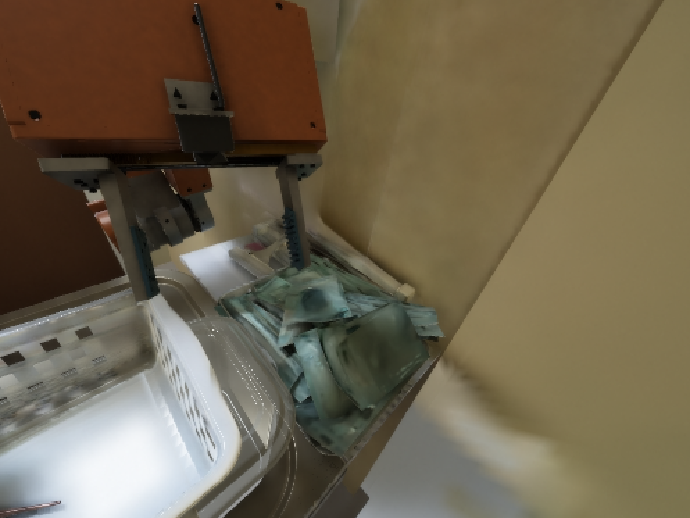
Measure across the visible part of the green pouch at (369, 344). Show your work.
Actual span ~ 9.9 cm
Endpoints: (356, 319), (392, 388)
Span in the image = sqrt((392 - 356)**2 + (388 - 319)**2) = 78 px
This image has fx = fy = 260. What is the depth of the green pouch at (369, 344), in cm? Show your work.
Depth = focal length * actual span / span in the image = 260 * 9.9 / 78 = 33.0 cm
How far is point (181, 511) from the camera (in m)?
0.132
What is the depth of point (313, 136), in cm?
17.9
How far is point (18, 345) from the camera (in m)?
0.202
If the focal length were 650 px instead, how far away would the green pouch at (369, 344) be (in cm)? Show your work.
Depth = focal length * actual span / span in the image = 650 * 9.9 / 78 = 82.5 cm
